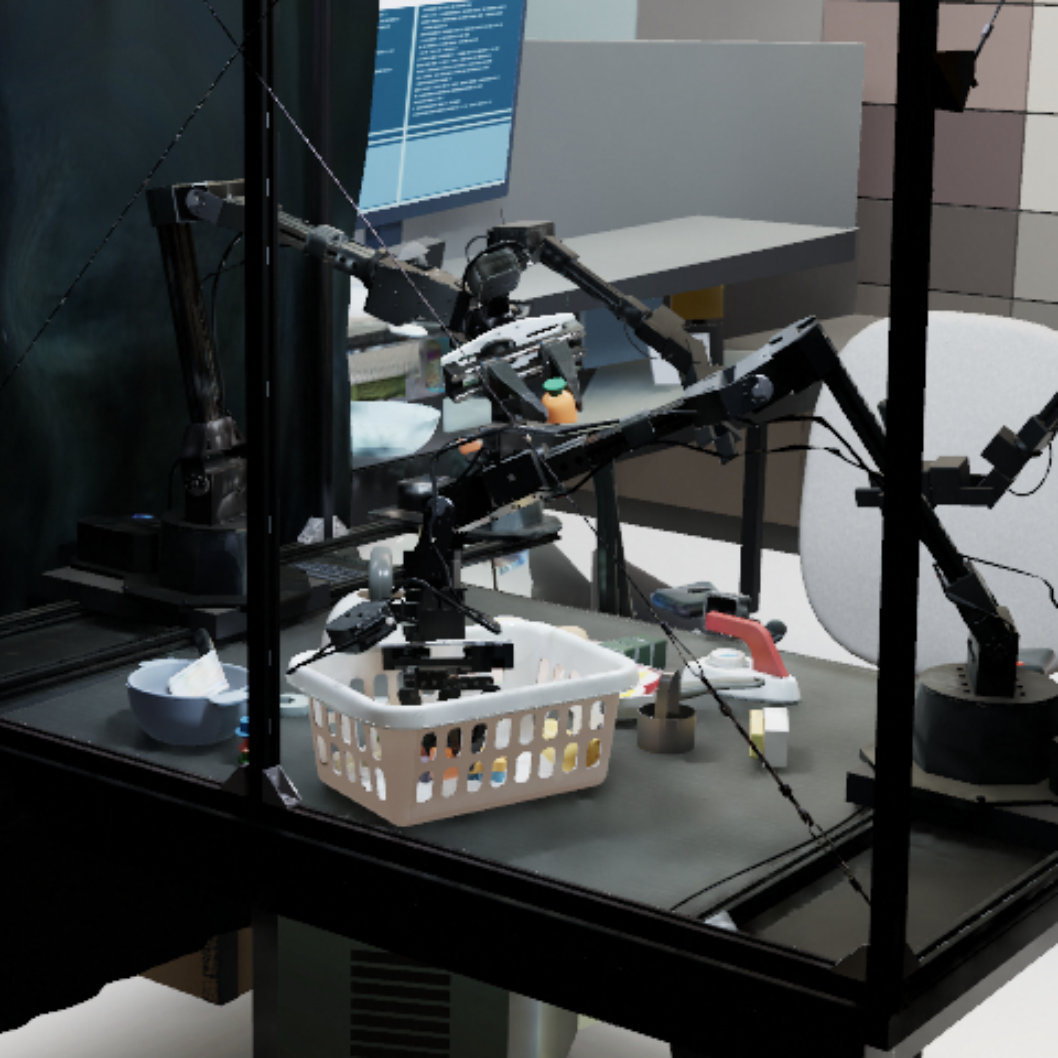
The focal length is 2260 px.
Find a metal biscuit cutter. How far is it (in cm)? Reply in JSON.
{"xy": [668, 730], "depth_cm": 212.1}
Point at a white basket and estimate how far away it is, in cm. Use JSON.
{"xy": [395, 781], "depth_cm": 189.6}
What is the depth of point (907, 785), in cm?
157.3
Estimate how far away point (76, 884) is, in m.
2.675
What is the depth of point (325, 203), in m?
2.747
